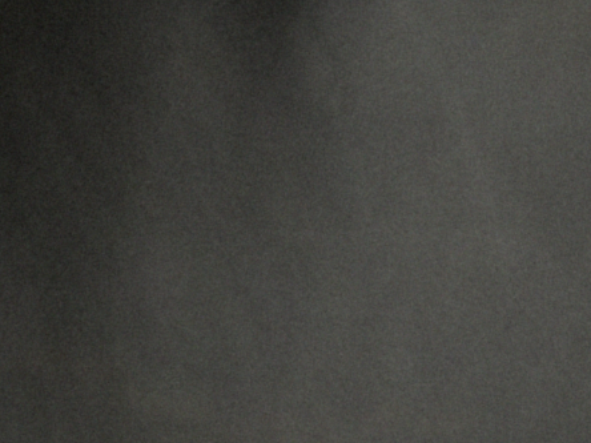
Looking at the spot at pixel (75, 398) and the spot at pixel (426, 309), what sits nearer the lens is the spot at pixel (426, 309).
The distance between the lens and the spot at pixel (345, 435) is 420 mm.
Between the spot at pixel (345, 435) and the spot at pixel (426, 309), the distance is 112 mm.
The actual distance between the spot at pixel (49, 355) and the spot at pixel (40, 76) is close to 202 mm.
